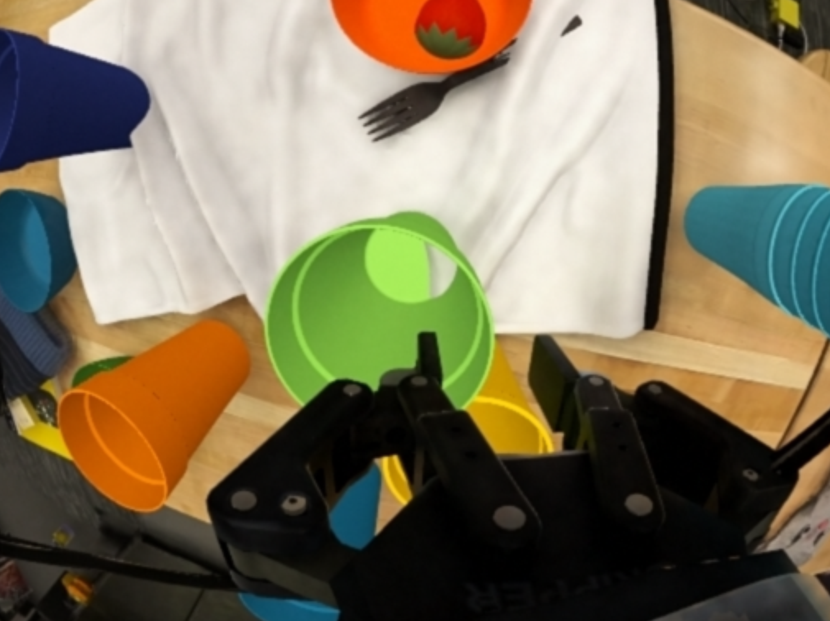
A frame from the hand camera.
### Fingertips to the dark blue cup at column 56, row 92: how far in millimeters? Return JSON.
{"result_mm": 271}

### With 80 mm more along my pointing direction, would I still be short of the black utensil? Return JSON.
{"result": true}

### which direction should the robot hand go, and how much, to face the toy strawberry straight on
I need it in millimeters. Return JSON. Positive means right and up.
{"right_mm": -10, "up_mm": 150}

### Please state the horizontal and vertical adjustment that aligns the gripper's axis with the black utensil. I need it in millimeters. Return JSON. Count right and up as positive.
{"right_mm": -18, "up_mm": 119}

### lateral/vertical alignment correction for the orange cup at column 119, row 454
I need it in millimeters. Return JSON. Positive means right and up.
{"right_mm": -232, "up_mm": -109}

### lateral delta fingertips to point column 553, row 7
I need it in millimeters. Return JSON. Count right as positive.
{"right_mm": 66}

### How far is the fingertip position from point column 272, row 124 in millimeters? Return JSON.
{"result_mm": 219}

